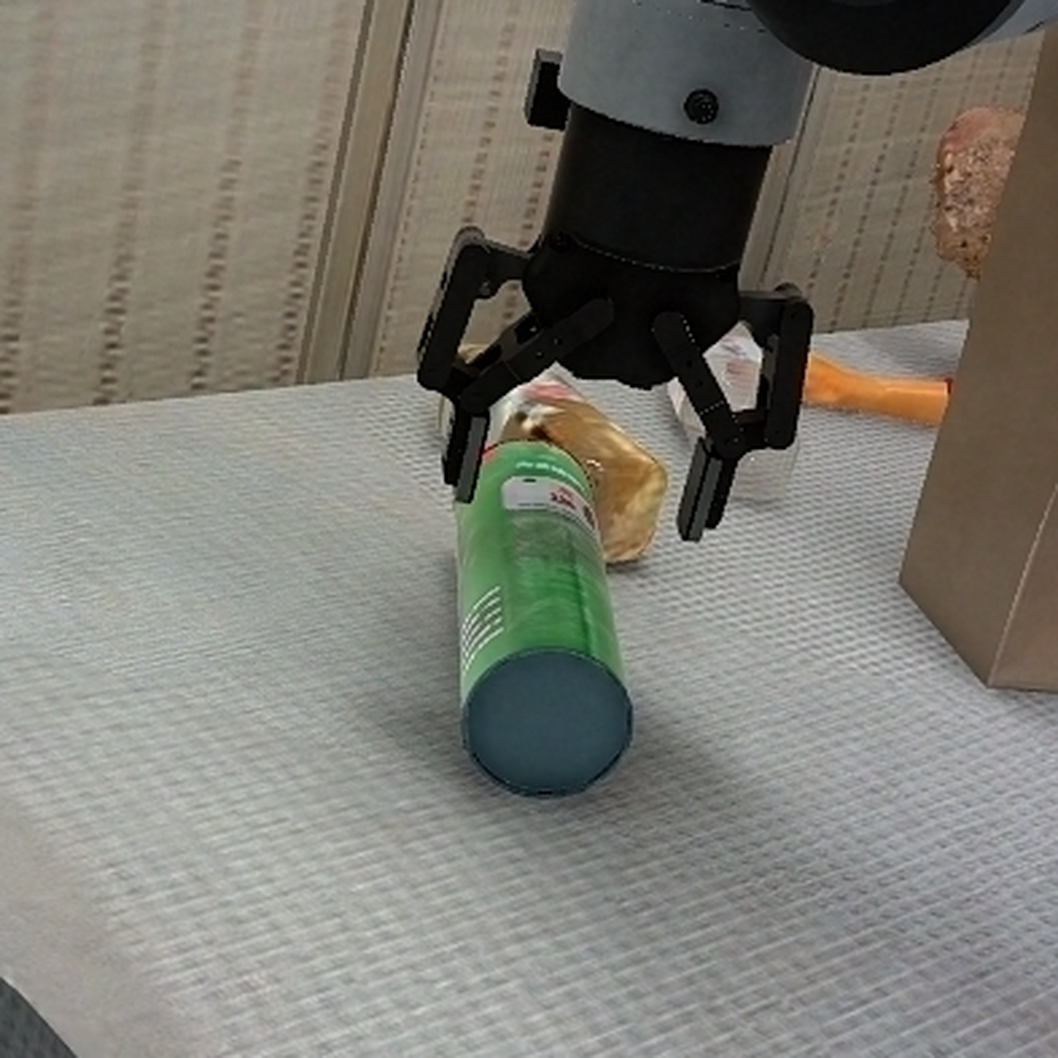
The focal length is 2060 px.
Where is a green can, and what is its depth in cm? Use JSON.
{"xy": [542, 693], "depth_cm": 76.1}
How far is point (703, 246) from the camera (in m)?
0.735
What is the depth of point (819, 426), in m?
1.227
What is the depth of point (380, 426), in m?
1.091
